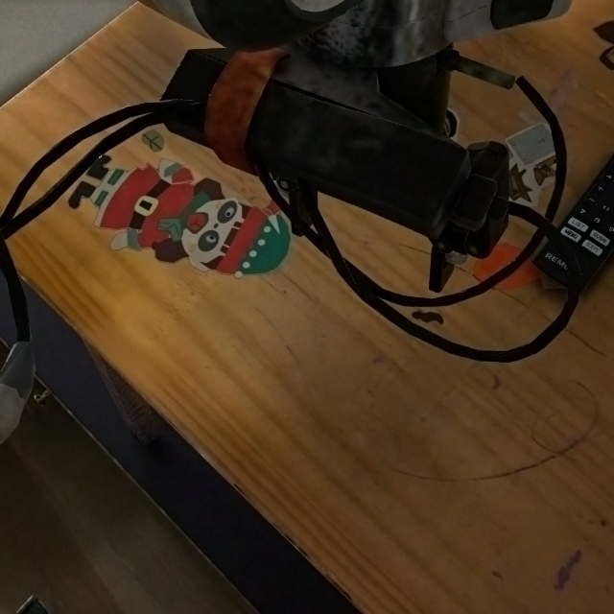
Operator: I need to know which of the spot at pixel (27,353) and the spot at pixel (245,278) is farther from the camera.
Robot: The spot at pixel (245,278).
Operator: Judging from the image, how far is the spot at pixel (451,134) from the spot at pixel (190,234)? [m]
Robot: 0.197 m.
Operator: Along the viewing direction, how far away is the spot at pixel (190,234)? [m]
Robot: 0.758 m.
